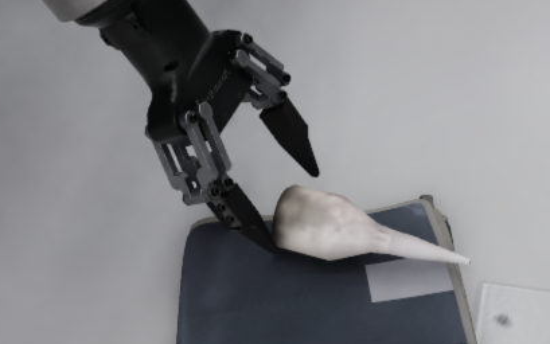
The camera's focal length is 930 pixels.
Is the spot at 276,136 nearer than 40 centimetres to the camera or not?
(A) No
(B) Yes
A
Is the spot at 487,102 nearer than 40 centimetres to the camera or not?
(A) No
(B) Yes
A
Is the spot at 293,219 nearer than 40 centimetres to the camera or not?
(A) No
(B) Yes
A
